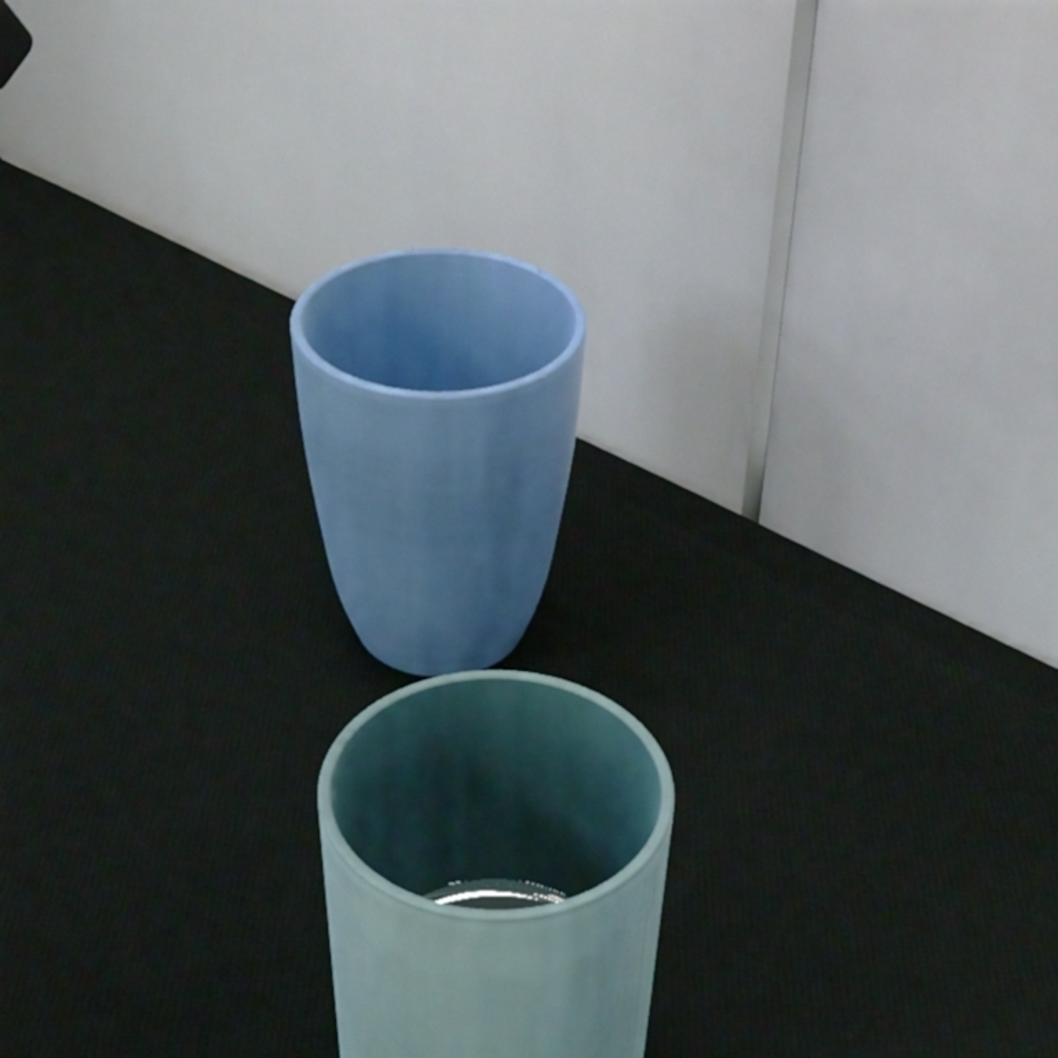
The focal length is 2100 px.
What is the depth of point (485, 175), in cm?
68.8
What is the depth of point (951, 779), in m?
0.575
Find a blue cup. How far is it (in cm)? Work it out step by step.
Pixel: (463, 437)
Edge pixels: (307, 462), (571, 462)
Size in the image = 571 - 307 = 264 px
Actual size ≈ 7.1 cm
Distance = focal length × actual size / size in the image = 2100 × 7.1 / 264 = 56.5 cm
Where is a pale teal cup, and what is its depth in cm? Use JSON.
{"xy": [547, 885], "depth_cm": 47.7}
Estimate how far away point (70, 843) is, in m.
0.548
